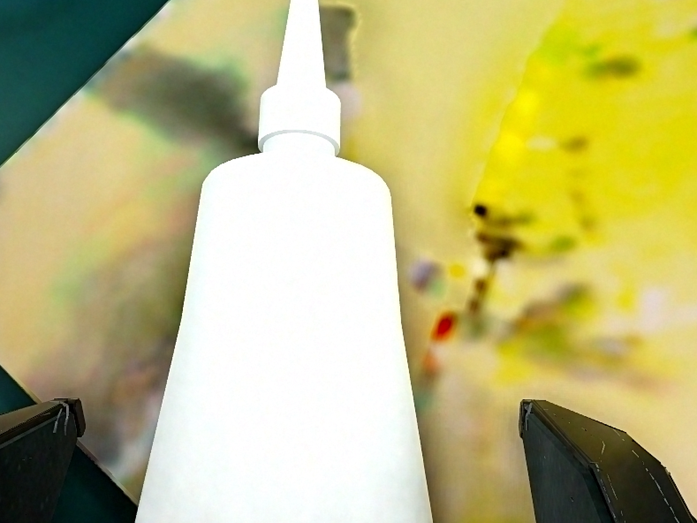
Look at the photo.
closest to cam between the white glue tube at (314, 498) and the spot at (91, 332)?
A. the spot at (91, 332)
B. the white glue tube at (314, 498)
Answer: B
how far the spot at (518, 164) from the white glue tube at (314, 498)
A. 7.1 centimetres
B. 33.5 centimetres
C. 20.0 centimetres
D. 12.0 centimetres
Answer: A
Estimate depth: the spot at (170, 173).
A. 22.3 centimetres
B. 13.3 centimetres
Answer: B
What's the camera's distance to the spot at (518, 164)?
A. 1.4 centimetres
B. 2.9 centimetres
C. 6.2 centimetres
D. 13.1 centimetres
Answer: D
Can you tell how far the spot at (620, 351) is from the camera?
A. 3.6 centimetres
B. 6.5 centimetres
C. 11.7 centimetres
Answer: C
